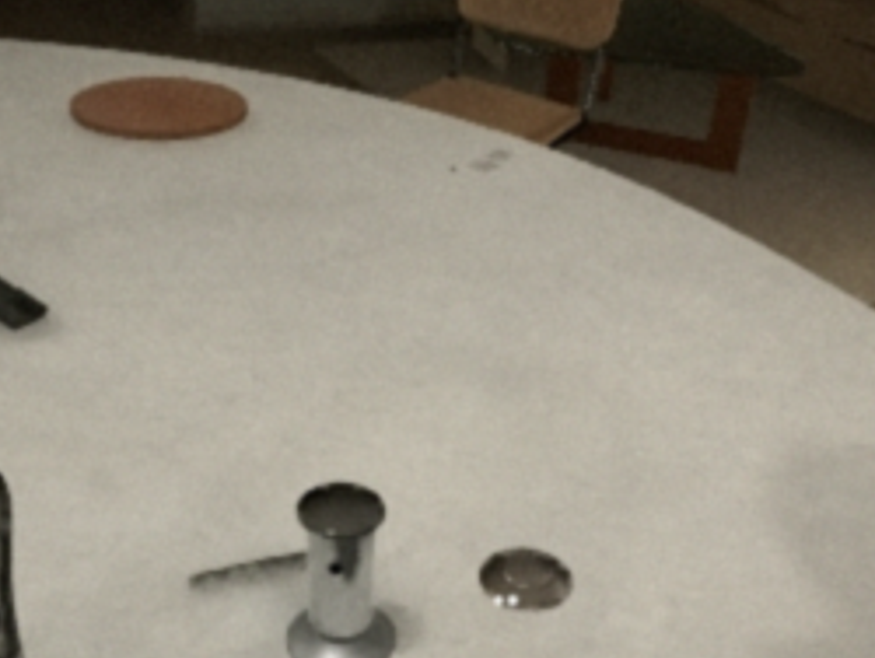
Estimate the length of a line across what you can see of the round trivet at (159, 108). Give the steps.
Real span ~ 16.8 cm
Edge pixels: (70, 108), (247, 108)
Span in pixels = 247 - 70 = 177 px
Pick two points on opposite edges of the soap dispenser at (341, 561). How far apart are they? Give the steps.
Real span ~ 7.1 cm
Edge pixels: (341, 483), (341, 637)
Span in pixels = 637 - 483 = 154 px
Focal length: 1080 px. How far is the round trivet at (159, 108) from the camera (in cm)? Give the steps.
Depth = focal length * real span / span in pixels = 1080 * 16.8 / 177 = 102.5 cm
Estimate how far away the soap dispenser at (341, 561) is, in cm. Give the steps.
Depth = focal length * real span / span in pixels = 1080 * 7.1 / 154 = 49.8 cm
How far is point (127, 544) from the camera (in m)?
0.552
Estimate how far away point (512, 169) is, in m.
1.032
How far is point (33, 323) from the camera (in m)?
0.728
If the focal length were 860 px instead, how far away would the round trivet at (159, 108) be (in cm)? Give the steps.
Depth = focal length * real span / span in pixels = 860 * 16.8 / 177 = 81.6 cm
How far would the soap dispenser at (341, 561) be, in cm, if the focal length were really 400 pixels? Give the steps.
Depth = focal length * real span / span in pixels = 400 * 7.1 / 154 = 18.4 cm
